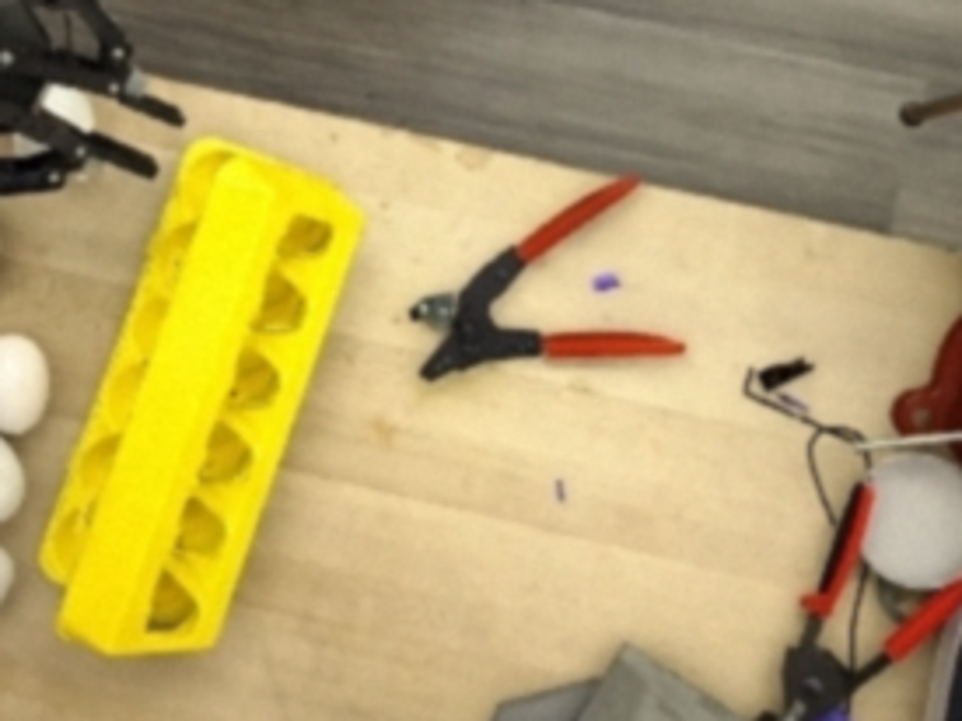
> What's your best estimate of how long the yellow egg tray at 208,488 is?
28.9 cm
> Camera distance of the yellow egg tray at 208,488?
79.3 cm
